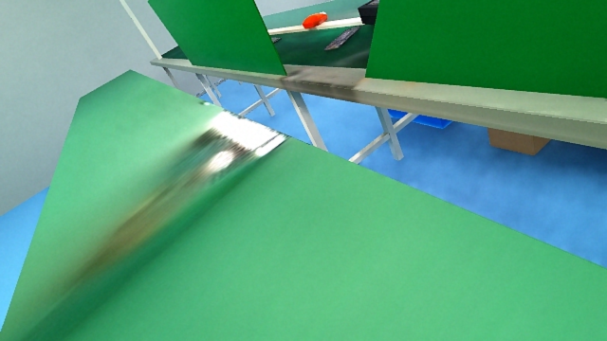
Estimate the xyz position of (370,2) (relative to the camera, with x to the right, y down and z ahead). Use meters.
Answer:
(0.229, -0.577, 1.204)

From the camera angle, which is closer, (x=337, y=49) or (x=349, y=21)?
(x=337, y=49)

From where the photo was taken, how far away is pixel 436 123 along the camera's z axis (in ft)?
5.822

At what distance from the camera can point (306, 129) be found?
1435 millimetres

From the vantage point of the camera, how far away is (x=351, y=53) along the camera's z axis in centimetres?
110.2

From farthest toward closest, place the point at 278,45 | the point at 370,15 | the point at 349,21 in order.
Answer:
the point at 278,45
the point at 349,21
the point at 370,15

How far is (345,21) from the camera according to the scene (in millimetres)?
1414

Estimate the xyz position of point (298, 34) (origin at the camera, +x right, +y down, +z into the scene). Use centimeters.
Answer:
(-2.5, -65.3, 168.5)

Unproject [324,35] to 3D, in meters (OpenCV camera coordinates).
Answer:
(0.088, -0.555, 1.441)

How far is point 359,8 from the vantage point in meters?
1.200

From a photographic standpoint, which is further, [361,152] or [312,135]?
[361,152]

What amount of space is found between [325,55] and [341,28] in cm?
27.5

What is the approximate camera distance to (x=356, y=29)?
1.268 meters

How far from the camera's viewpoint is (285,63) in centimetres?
134.5

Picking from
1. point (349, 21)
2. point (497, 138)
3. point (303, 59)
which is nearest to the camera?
point (303, 59)

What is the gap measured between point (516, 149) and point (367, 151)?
1.996 ft

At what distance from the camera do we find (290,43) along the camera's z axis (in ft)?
5.269

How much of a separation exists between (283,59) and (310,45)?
4.81 inches

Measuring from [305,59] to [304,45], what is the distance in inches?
7.85

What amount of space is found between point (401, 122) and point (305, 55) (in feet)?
2.001

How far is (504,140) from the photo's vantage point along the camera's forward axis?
1.478m

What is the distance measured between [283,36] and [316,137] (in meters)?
0.685
